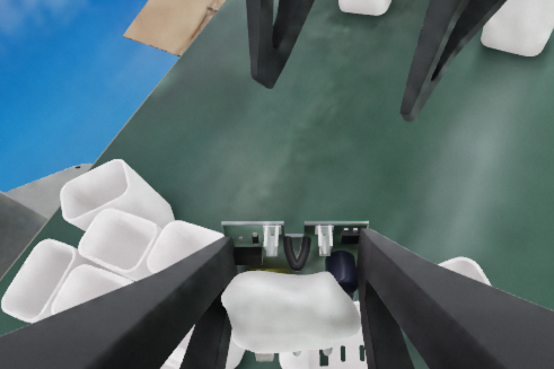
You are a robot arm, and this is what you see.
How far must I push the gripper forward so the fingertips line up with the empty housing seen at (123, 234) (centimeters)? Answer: 11.0 cm forward.
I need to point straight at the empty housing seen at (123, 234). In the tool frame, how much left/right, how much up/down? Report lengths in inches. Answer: In the tool frame, pointing the fingers straight at the empty housing seen at (123, 234) calls for a shift of 4.2 in to the left and 2.5 in down.
